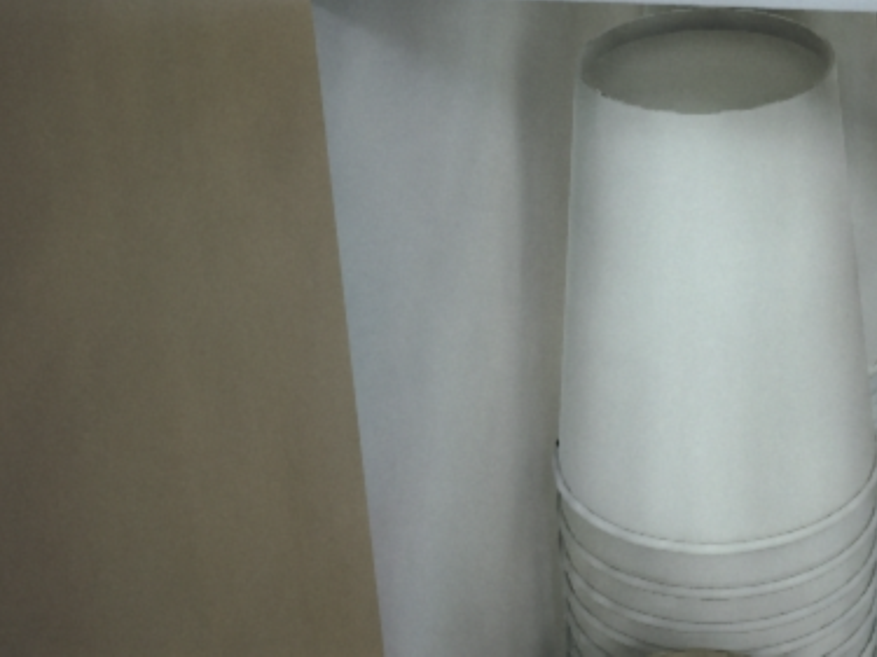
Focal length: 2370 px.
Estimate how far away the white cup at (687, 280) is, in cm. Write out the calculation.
Physical span: about 6.6 cm
Opposite edges: (565, 280), (858, 280)
Span in pixels = 858 - 565 = 293 px
Distance from the camera = focal length * physical span / span in pixels = 2370 * 6.6 / 293 = 53.4 cm
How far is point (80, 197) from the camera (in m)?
0.271
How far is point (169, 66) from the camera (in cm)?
30.0
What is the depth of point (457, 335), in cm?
49.0
